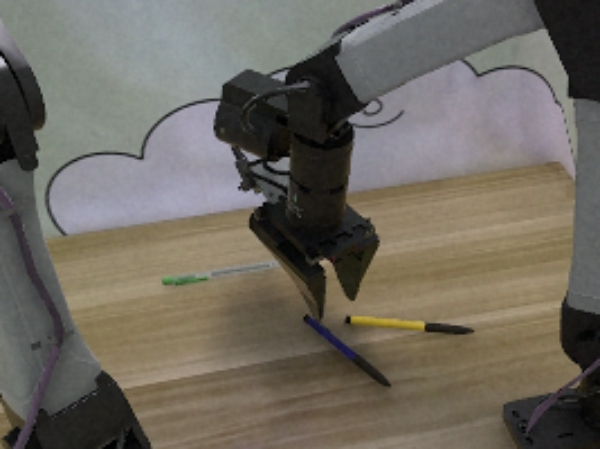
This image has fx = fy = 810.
Compare the depth of the spot at pixel x=587, y=308 and the spot at pixel x=288, y=340; which is closer to the camera?
Answer: spot at pixel x=587, y=308
which is deeper the spot at pixel x=234, y=104 or the spot at pixel x=405, y=270
Answer: spot at pixel x=405, y=270
Distance of the spot at pixel x=246, y=393 from the lens, in cm? Number only.
Answer: 84.4
For this image, determine the depth of the spot at pixel x=396, y=81. (in cm) Number only.
Answer: 65.5
i need the depth for the spot at pixel x=540, y=194
(in cm) Number only.
Answer: 111.7
